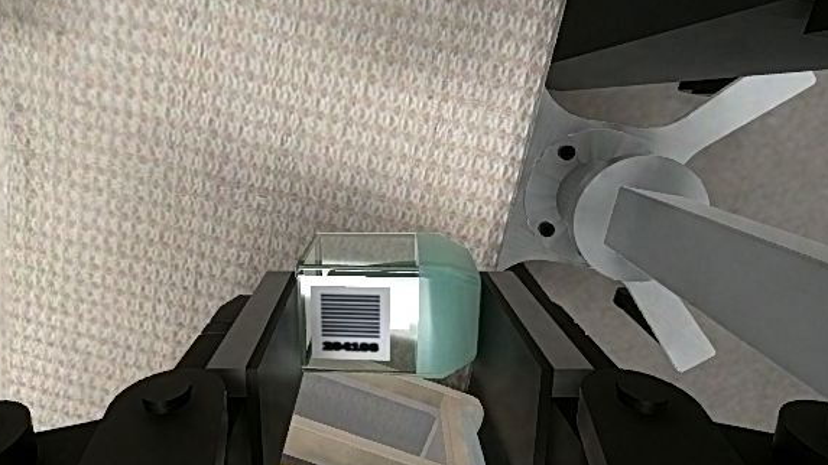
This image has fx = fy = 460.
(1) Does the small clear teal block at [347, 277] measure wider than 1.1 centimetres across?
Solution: Yes.
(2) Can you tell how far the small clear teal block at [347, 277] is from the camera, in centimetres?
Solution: 8.5 centimetres.
